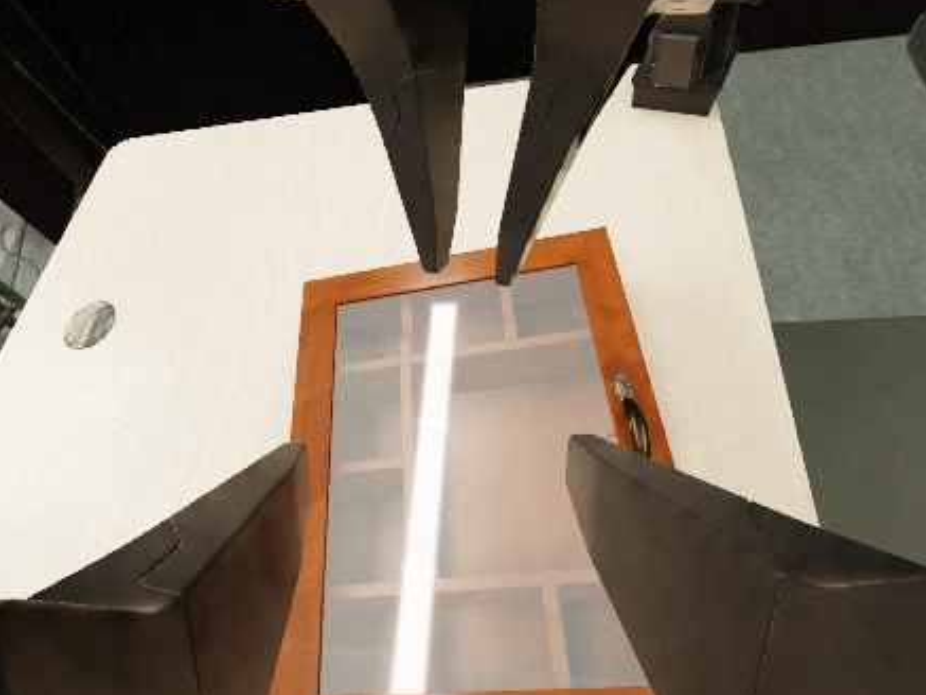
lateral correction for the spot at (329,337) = Left.
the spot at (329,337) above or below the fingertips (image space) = Above.
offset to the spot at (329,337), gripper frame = Left by 4.3 cm, down by 5.0 cm, forward by 24.6 cm.
